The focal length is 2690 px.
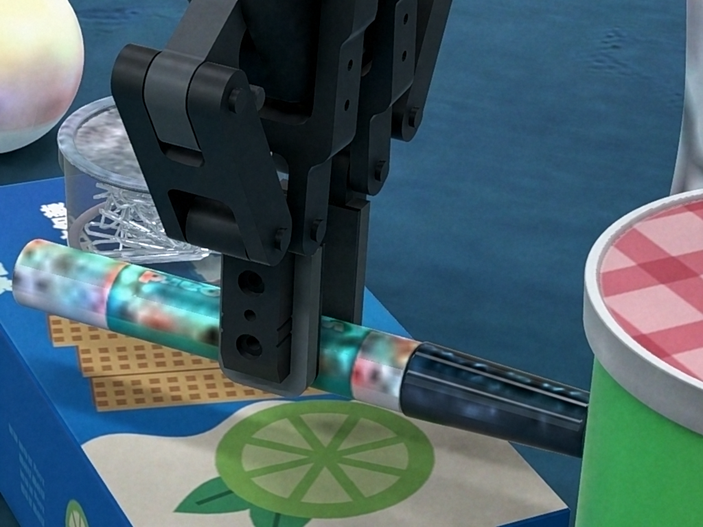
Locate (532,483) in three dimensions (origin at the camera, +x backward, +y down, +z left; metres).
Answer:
(-0.612, 0.050, -0.041)

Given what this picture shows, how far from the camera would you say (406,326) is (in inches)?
30.51

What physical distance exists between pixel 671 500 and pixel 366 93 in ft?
0.787

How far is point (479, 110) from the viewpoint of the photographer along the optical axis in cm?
90.9

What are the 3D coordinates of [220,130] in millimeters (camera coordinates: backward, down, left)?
(-521, -26, 25)

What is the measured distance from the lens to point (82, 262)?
628 millimetres

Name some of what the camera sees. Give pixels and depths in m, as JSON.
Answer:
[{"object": "teal marker", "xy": [178, 305], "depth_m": 0.616}]

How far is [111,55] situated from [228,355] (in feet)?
1.164

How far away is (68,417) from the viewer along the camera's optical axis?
62.5 centimetres

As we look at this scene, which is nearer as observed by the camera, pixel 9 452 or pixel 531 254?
pixel 9 452

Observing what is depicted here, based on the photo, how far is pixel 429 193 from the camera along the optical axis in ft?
2.795

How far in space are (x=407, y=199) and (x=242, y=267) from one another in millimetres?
268

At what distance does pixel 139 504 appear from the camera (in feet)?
1.952

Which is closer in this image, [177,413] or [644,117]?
[177,413]

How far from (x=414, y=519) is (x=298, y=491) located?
1.07 inches

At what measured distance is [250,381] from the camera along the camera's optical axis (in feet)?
1.985

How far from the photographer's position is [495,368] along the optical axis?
593 millimetres

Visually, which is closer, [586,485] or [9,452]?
[586,485]
